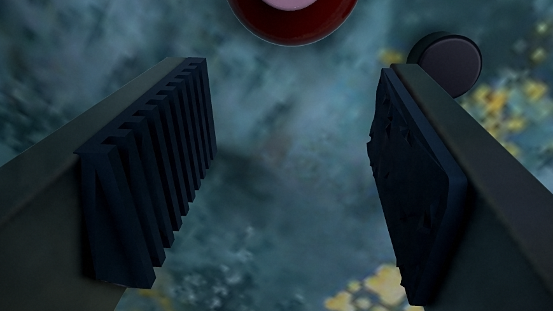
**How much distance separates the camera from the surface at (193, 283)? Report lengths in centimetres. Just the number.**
19.8

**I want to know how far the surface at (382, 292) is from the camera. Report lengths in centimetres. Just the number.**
19.1

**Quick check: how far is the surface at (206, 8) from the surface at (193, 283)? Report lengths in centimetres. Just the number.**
15.1

